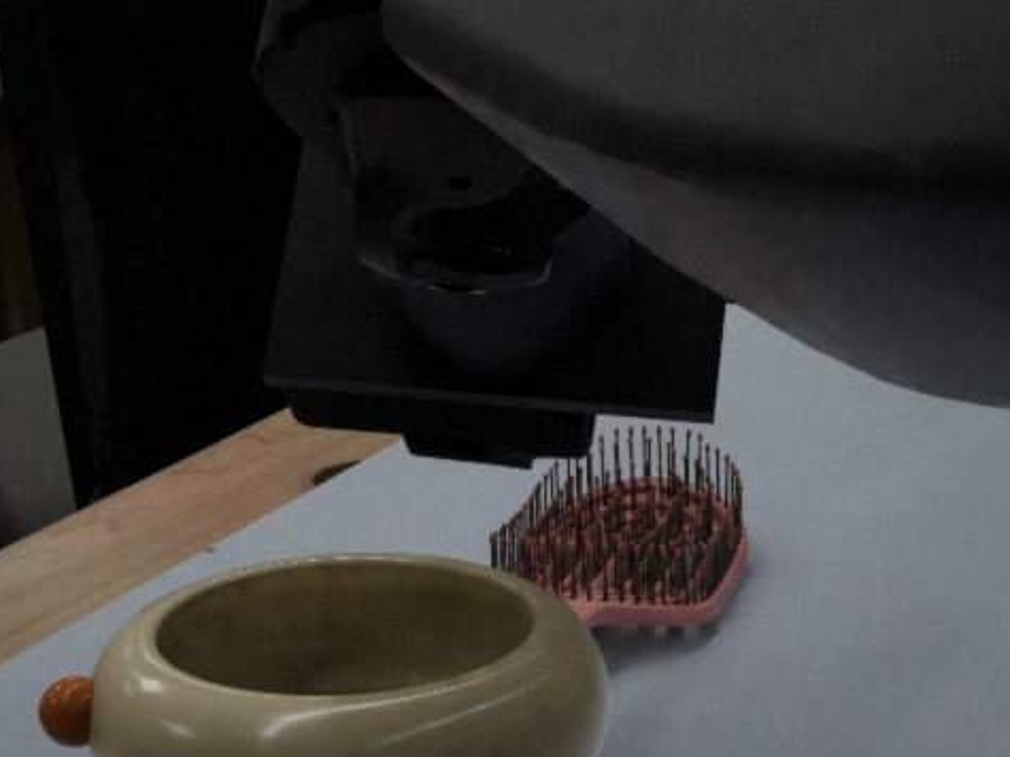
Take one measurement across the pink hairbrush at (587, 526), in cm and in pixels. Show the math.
Physical span ≈ 7.8 cm
Endpoints: (501, 526), (743, 526)
Span in the image = 743 − 501 = 242 px
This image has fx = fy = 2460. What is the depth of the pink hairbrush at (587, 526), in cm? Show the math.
Depth = focal length × physical span / span in the image = 2460 × 7.8 / 242 = 79.3 cm
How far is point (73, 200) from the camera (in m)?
2.03
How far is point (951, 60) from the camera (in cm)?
31.3
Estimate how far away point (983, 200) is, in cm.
31.3
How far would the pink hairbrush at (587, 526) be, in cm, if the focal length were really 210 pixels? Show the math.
Depth = focal length × physical span / span in the image = 210 × 7.8 / 242 = 6.8 cm
